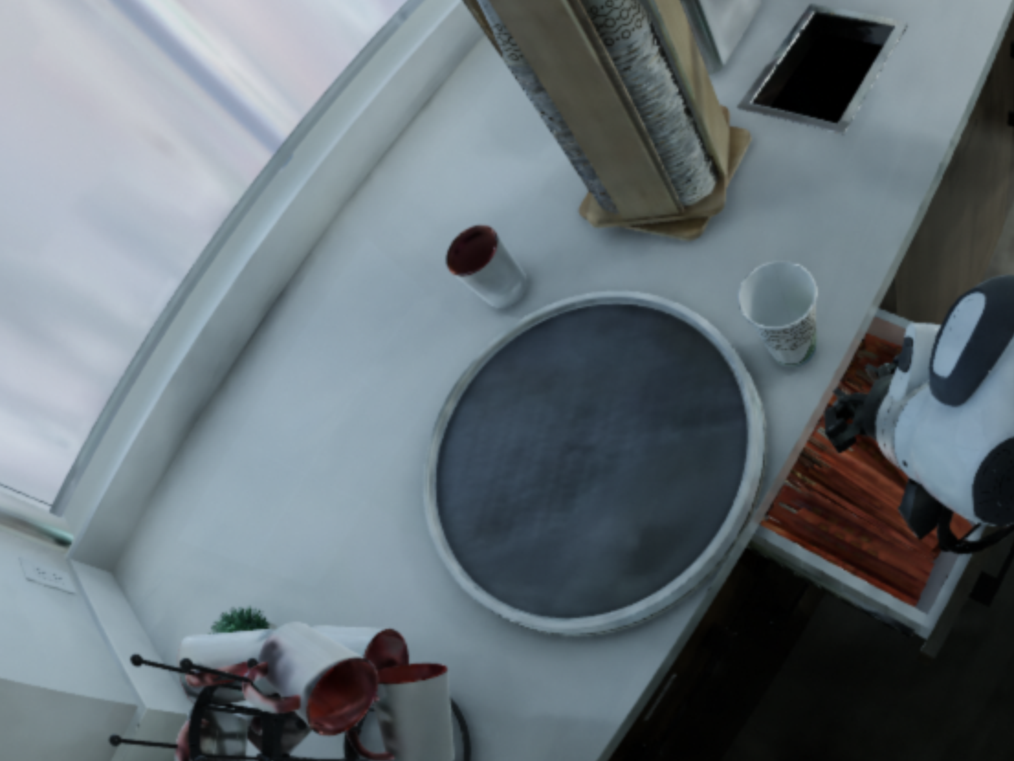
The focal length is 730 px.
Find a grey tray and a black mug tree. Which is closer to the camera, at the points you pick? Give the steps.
Grey tray: at (545, 503), depth ≈ 90.7 cm
Black mug tree: at (270, 752), depth ≈ 58.4 cm
Compare the depths: 58.4 < 90.7
Closer: black mug tree
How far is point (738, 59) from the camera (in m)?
1.135
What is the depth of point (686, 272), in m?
0.997
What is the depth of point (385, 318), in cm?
119.9
